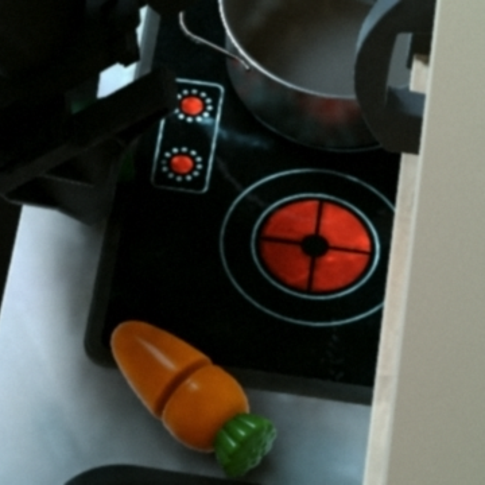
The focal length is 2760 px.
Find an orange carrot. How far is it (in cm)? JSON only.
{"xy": [229, 426], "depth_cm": 124.4}
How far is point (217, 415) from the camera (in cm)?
124.5
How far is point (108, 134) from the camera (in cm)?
124.1
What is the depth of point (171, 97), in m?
1.229
